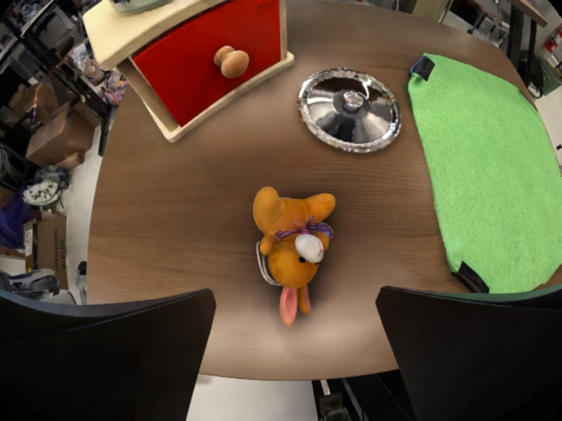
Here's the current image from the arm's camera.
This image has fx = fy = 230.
From this vantage point, how far off is the green cloth at pixel (486, 132)? Round it. Answer in a sentence.

The camera is separated from the green cloth at pixel (486, 132) by 0.18 m.

How far do you reckon the pot lid at pixel (347, 117) is from the green cloth at pixel (486, 132)? Round it. Answer in a sentence.

The direct distance between the pot lid at pixel (347, 117) and the green cloth at pixel (486, 132) works out to 0.17 m.

Depth estimate for the orange toy at pixel (293, 237), please. Round it. Answer in a sentence.

The depth of the orange toy at pixel (293, 237) is 0.15 m.

How far is the surface at (276, 66) from me, looking through this camera? Round it. Answer in a sentence.

The surface at (276, 66) is at a depth of 0.20 m.

Depth of the pot lid at pixel (347, 117) from the viewer? Round it. Answer in a sentence.

Judging by eye, the pot lid at pixel (347, 117) is 0.18 m from the camera.

The surface at (226, 31) and the surface at (178, 100): which is further from the camera? Answer in a sentence.

Out of the surface at (226, 31) and the surface at (178, 100), the one further from the camera is the surface at (178, 100).

What distance is there between the orange toy at pixel (293, 237) and the surface at (364, 186)? Round it. Answer in a sentence.

The real-world distance between the orange toy at pixel (293, 237) and the surface at (364, 186) is approximately 0.07 m.

